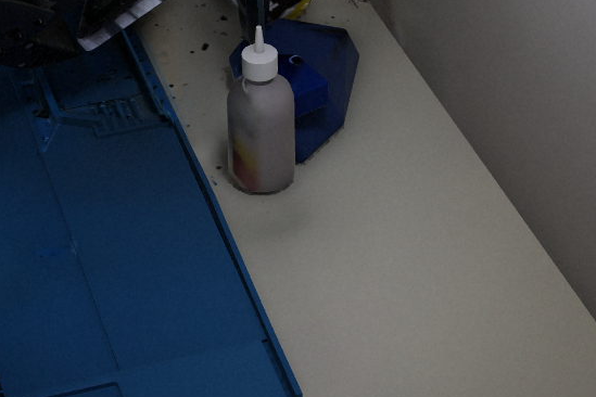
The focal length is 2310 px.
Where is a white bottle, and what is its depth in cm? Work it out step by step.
Location: (262, 124)
Edges: (228, 133), (293, 132)
Span in pixels = sqrt((293 - 228)**2 + (133 - 132)**2) = 65 px
Real span ~ 3.7 cm
Depth = focal length * real span / span in pixels = 2310 * 3.7 / 65 = 131.5 cm
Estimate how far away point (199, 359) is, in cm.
120.0
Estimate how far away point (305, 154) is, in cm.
133.8
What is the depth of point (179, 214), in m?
1.30
